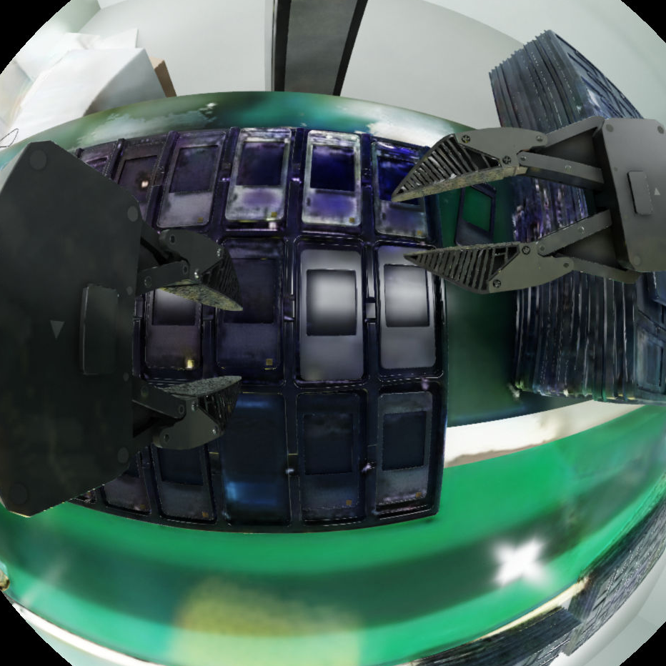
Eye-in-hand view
- Depth check: which is nearer the camera, the spot at [542, 372] or the spot at [80, 183]?
- the spot at [80, 183]
- How far apart are the black tray grid at [267, 395] and the spot at [406, 376] in real space, point to point? Roughly is fine. Don't use digits.
- twelve centimetres
- Can you tell how far the spot at [406, 376] is from the camera? Roughly is fine. Don't use digits.
- twenty-five centimetres
- The black tray grid at [267, 395] closer than 40 centimetres to the lens?
- yes
- What's the depth of the spot at [161, 146] in this frame? Roughly is fine. Don't use digits.
- twenty-three centimetres
